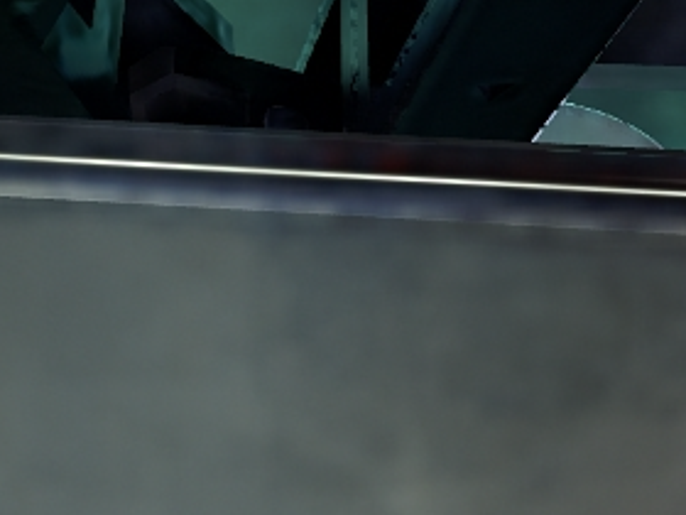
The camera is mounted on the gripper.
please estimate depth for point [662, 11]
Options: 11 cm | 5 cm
11 cm
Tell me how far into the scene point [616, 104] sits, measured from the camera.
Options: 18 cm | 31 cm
18 cm
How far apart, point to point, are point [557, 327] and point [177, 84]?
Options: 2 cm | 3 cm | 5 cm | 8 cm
8 cm
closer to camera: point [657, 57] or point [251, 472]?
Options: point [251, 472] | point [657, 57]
point [251, 472]
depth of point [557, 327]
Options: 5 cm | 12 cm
5 cm
